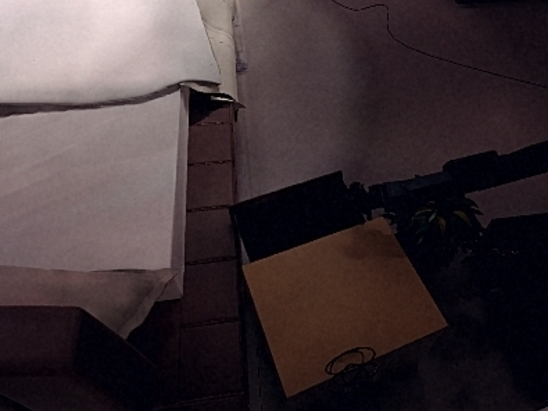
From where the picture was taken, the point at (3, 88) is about 5.7 feet away.
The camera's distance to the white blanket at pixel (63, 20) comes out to 6.6 feet.
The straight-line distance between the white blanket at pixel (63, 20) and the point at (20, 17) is 0.6 feet.
